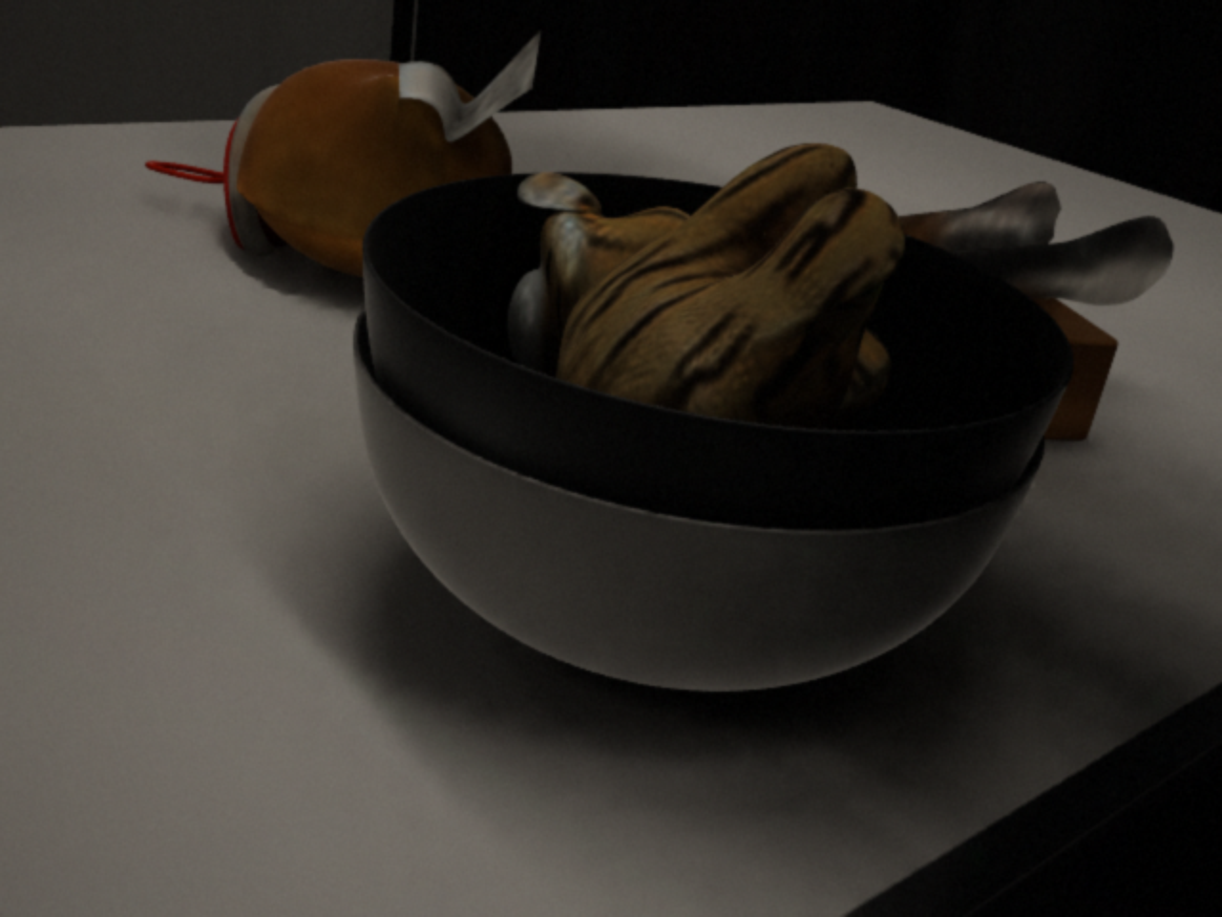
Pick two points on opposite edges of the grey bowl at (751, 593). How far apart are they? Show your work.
Actual span ≈ 13.7 cm
Edge pixels: (370, 470), (971, 584)
Span in pixels = √((971 - 370)² + (584 - 470)²) = 612 px
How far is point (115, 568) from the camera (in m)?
0.332
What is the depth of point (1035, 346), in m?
0.332
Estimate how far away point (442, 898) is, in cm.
24.9
